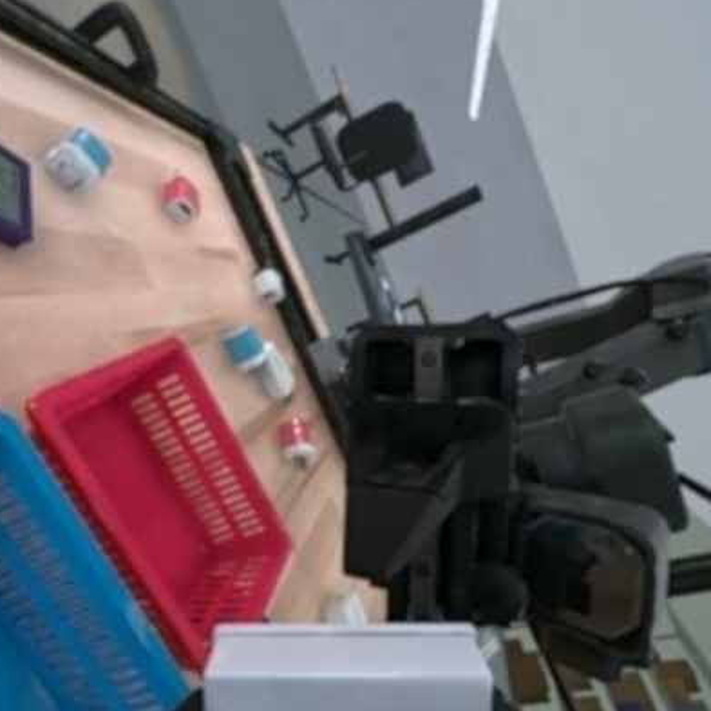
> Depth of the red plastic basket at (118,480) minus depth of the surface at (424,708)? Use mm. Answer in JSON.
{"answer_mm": 161}
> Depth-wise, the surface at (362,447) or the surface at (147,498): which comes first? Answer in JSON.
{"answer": "surface at (362,447)"}
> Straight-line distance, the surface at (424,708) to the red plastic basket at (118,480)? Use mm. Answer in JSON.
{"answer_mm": 222}
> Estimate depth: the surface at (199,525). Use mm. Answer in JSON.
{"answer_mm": 279}
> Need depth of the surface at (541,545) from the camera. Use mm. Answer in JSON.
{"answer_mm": 174}
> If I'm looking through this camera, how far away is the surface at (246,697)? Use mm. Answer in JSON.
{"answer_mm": 77}
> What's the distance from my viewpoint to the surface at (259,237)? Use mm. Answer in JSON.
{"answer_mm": 569}
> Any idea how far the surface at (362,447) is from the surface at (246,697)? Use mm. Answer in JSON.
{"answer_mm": 86}
